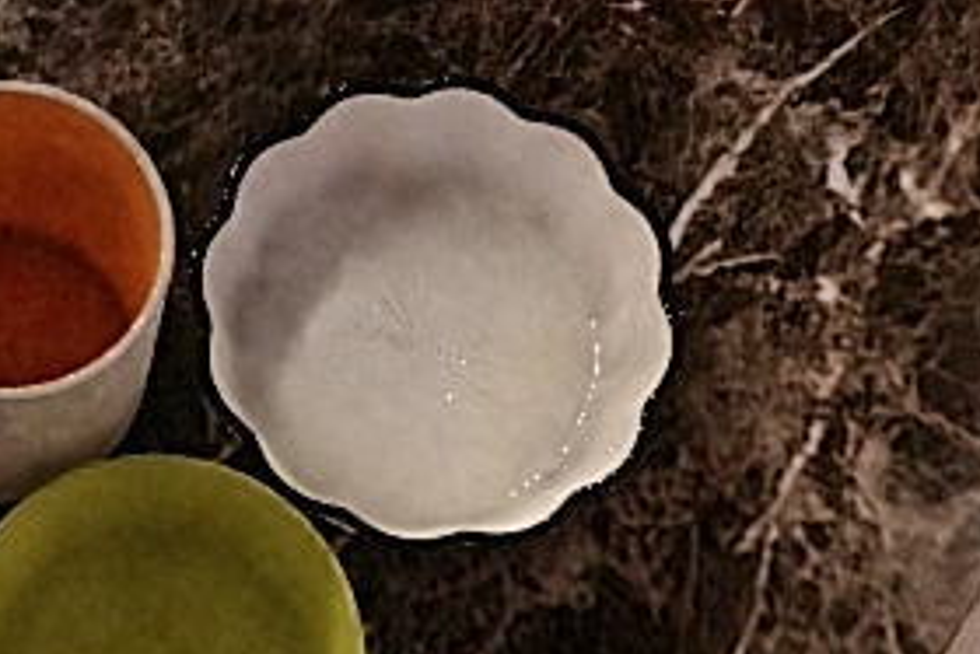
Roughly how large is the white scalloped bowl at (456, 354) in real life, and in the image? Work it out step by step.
Real span ≈ 13.6 cm
Edge pixels: (200, 332), (671, 293)
Span in pixels = √((671 − 200)² + (332 − 293)²) = 473 px
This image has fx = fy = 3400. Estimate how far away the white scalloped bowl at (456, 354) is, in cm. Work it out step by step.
Depth = focal length × real span / span in pixels = 3400 × 13.6 / 473 = 97.8 cm
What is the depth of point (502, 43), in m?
1.043
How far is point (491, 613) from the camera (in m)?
0.978
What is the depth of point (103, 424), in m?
0.932
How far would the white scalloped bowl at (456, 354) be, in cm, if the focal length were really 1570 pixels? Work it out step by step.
Depth = focal length × real span / span in pixels = 1570 × 13.6 / 473 = 45.1 cm
